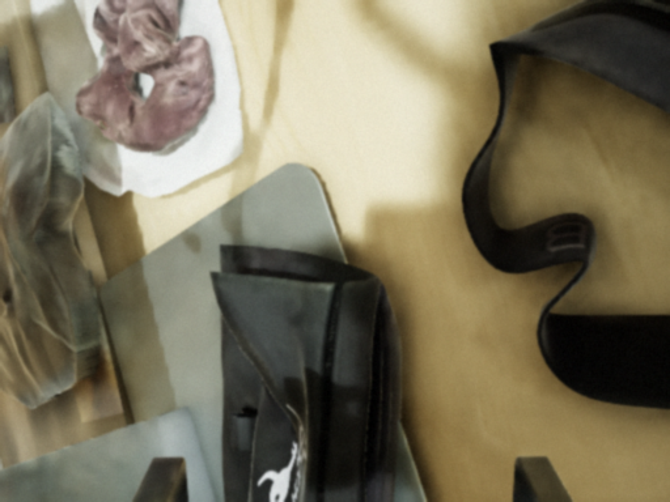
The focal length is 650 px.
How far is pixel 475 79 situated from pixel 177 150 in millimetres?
181

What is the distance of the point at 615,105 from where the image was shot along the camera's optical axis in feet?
0.659

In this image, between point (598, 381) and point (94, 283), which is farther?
point (94, 283)

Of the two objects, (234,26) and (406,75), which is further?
(234,26)

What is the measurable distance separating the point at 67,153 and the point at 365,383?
0.252 m

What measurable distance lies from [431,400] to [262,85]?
16.1 centimetres

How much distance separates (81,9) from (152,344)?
0.204 meters

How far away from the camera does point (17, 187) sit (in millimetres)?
398

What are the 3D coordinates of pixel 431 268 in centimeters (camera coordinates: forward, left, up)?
(25.4, -3.7, -0.7)

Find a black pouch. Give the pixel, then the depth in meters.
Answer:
(326, 384), 0.246 meters

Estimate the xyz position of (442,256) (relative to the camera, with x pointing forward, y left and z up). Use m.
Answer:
(0.249, -0.041, -0.002)

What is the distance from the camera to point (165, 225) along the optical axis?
1.223ft

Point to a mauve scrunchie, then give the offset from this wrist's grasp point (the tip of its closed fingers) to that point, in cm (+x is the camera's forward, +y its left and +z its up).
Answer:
(170,98), offset (16.3, 8.4, 12.9)

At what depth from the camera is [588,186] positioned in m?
0.209

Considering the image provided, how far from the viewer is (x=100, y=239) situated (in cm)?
42.6

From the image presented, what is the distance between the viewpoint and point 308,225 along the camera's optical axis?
0.935 ft

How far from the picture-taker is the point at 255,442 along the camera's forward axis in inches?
11.67

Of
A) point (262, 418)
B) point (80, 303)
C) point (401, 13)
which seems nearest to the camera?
point (401, 13)

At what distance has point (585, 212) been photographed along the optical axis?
8.30 inches

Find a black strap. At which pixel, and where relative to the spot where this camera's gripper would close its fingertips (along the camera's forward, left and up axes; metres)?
[615, 52], offset (0.015, -0.071, 0.107)
